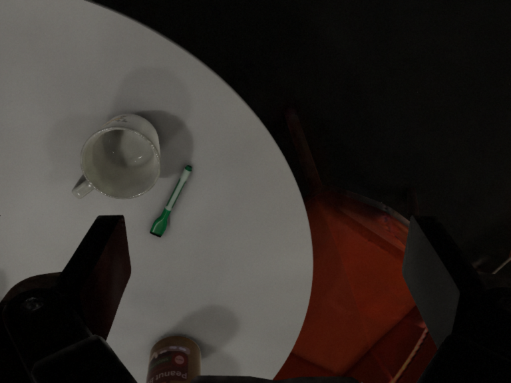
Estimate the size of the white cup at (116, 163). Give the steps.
Real size ≈ 10.7 cm
Edge pixels: (116, 198), (117, 115)
Size in pixels = sqrt((117 - 116)^2 + (198 - 115)^2) = 83 px
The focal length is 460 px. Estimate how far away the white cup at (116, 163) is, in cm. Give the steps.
Depth = focal length * real size / size in pixels = 460 * 10.7 / 83 = 59.3 cm
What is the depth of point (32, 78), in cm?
58.3
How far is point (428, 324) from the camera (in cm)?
12.2
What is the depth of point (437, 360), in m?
0.076
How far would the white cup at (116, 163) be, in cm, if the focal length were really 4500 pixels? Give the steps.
Depth = focal length * real size / size in pixels = 4500 * 10.7 / 83 = 580.1 cm
